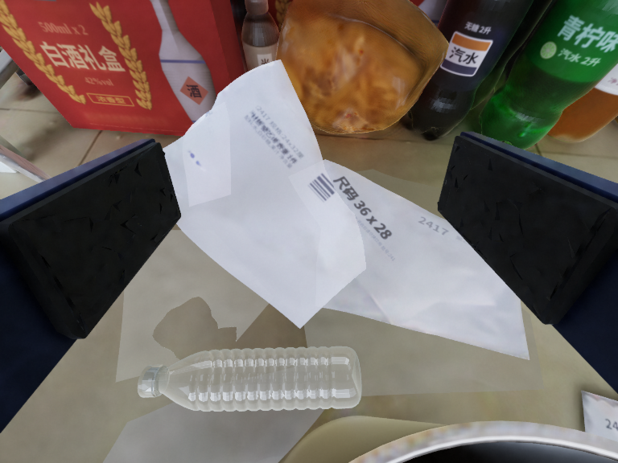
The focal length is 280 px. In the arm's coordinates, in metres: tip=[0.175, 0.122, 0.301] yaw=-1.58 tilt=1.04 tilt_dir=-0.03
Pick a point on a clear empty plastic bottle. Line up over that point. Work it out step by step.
Clear empty plastic bottle: pixel (269, 372)
Spot straight below the gripper: (302, 325)
Error right in the image ≈ -0.035 m
Error up in the image ≈ -0.051 m
Image right, in the arm's axes = (cos(yaw), sin(yaw)) = (cos(-1.58), sin(-1.58)) = (-0.009, -1.000)
Image up, in the arm's axes = (-sin(yaw), cos(yaw)) = (1.000, -0.009)
Move = error right × image right + error up × image up = -0.035 × (-0.009, -1.000) + (-0.051) × (1.000, -0.009) = (-0.051, 0.035) m
Goal = tip + move = (0.175, 0.122) + (-0.051, 0.035) = (0.124, 0.157) m
Length of the move = √((-0.051)² + 0.035²) = 0.062 m
Lined up already (within 0.02 m)? 0.062 ≥ 0.02, so no
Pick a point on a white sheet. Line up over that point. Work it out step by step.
White sheet: pixel (243, 198)
Spot straight below the gripper: (302, 325)
Error right in the image ≈ -0.072 m
Error up in the image ≈ 0.145 m
Image right, in the arm's axes = (cos(yaw), sin(yaw)) = (cos(-1.58), sin(-1.58)) = (-0.009, -1.000)
Image up, in the arm's axes = (-sin(yaw), cos(yaw)) = (1.000, -0.009)
Move = error right × image right + error up × image up = -0.072 × (-0.009, -1.000) + 0.145 × (1.000, -0.009) = (0.146, 0.071) m
Goal = tip + move = (0.175, 0.122) + (0.146, 0.071) = (0.321, 0.193) m
Length of the move = √(0.146² + 0.071²) = 0.162 m
Lined up already (within 0.02 m)? 0.162 ≥ 0.02, so no
